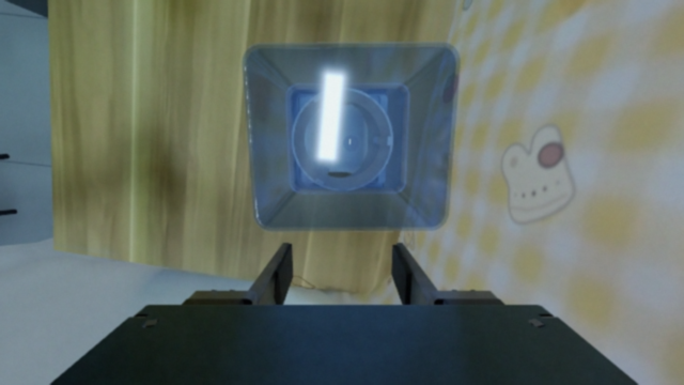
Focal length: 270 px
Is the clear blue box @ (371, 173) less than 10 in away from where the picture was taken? Yes
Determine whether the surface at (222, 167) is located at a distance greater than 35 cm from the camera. Yes
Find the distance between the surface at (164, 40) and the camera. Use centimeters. 41.2 cm
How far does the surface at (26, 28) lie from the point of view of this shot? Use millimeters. 1083 mm
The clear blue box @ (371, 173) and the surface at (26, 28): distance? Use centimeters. 172.5 cm
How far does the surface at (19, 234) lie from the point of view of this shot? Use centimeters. 126.0 cm
